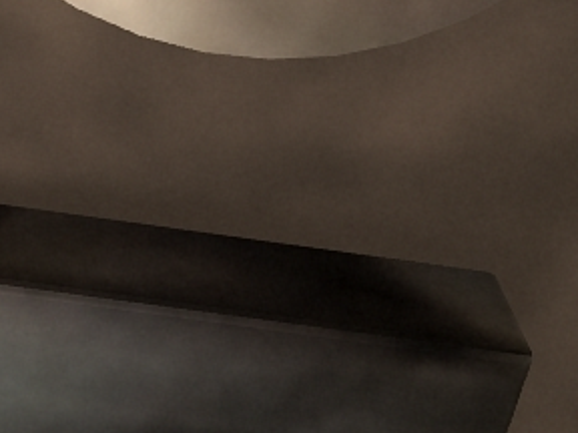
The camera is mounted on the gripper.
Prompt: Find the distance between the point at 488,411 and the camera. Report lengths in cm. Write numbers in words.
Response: nine centimetres

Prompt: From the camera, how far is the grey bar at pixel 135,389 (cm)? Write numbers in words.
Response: nine centimetres

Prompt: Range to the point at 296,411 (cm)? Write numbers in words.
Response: nine centimetres

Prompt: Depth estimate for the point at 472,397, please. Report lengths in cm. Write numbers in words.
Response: nine centimetres

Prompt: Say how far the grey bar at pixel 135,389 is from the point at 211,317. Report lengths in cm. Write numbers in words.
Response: one centimetre

